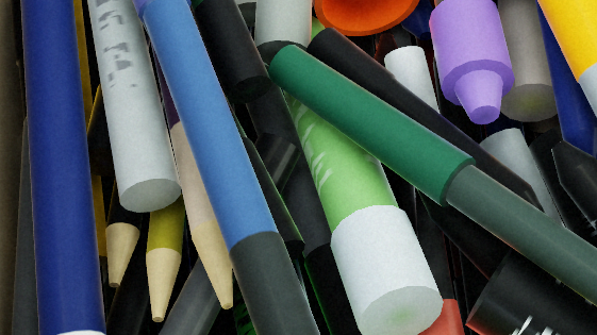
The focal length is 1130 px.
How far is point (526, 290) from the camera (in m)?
0.201
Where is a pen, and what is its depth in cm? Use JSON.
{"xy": [67, 219], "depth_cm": 21.3}
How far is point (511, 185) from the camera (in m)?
0.214
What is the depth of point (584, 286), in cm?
19.5
